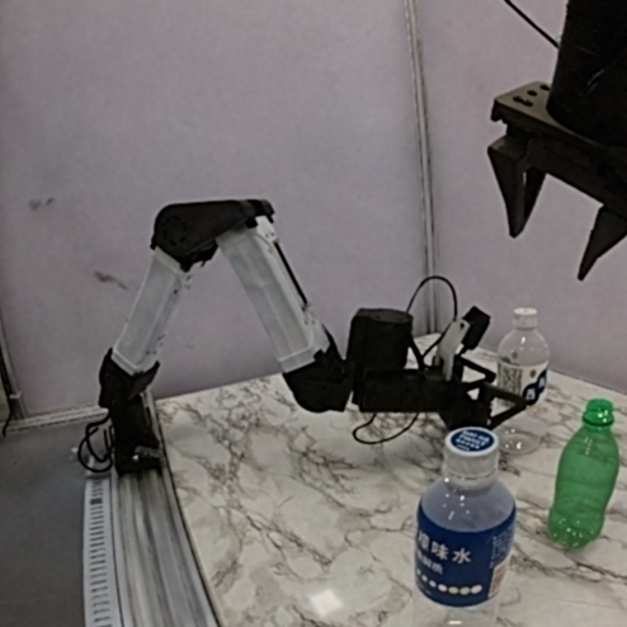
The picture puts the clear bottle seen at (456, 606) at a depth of 210 millimeters.
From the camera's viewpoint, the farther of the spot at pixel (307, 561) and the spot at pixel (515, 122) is the spot at pixel (307, 561).
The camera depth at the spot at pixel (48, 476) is 546 millimeters.
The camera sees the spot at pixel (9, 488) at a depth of 505 millimeters.
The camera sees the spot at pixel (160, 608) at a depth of 329 millimeters.
